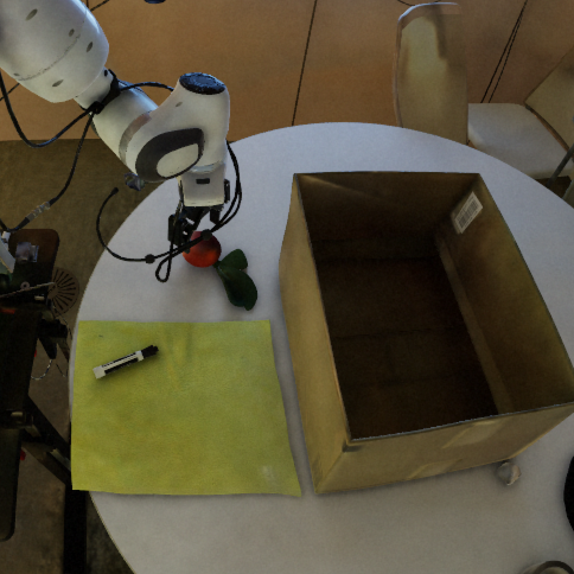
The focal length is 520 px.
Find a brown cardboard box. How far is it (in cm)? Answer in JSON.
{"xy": [409, 378], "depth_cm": 93.2}
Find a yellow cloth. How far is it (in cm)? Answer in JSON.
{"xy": [229, 442], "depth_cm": 79.0}
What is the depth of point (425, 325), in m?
1.009
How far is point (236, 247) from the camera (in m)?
1.045
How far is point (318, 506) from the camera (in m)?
0.760
